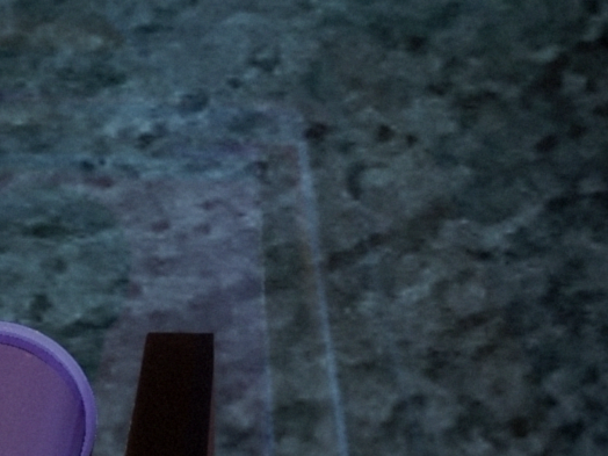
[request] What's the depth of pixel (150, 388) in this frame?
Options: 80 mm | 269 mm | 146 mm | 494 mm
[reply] 146 mm
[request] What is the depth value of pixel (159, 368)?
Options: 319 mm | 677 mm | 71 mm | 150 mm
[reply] 150 mm
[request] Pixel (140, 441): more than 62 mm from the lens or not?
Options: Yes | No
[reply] Yes
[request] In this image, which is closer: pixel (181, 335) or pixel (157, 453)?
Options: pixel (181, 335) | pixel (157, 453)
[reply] pixel (157, 453)
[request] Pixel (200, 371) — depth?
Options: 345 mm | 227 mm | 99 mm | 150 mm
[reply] 150 mm
